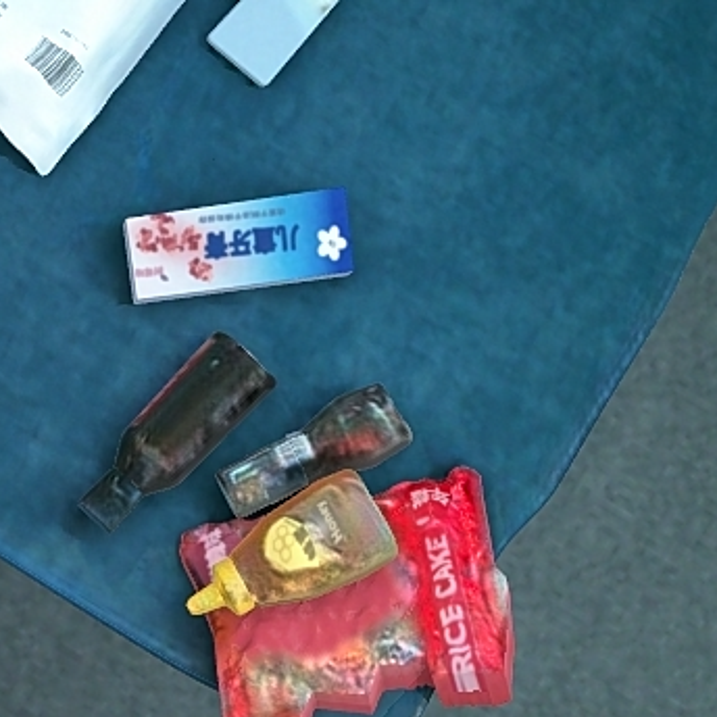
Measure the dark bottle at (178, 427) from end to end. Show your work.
True span ~ 11.9 cm
Opposite edges: (129, 479), (249, 354)
Apparent span = sqrt((249 - 129)**2 + (479 - 354)**2) = 173 px
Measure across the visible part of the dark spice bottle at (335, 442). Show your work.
True span ~ 7.6 cm
Opposite edges: (299, 460), (398, 411)
Apparent span = sqrt((398 - 299)**2 + (460 - 411)**2) = 110 px
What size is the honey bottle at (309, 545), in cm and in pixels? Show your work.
True span ~ 10.5 cm
Opposite edges: (242, 581), (378, 509)
Apparent span = sqrt((378 - 242)**2 + (581 - 509)**2) = 154 px
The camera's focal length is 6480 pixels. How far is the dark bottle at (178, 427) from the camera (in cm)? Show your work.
Depth = focal length * true span / apparent span = 6480 * 11.9 / 173 = 445.7 cm
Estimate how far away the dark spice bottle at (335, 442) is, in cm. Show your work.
Depth = focal length * true span / apparent span = 6480 * 7.6 / 110 = 447.7 cm
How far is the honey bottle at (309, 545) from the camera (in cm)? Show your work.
Depth = focal length * true span / apparent span = 6480 * 10.5 / 154 = 441.8 cm
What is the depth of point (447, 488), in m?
4.476
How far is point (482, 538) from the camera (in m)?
4.473
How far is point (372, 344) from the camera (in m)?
4.495
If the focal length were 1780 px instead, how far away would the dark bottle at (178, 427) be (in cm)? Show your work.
Depth = focal length * true span / apparent span = 1780 * 11.9 / 173 = 122.4 cm
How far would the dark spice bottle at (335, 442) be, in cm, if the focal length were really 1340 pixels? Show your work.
Depth = focal length * true span / apparent span = 1340 * 7.6 / 110 = 92.6 cm
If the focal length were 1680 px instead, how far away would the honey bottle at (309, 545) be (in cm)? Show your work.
Depth = focal length * true span / apparent span = 1680 * 10.5 / 154 = 114.5 cm
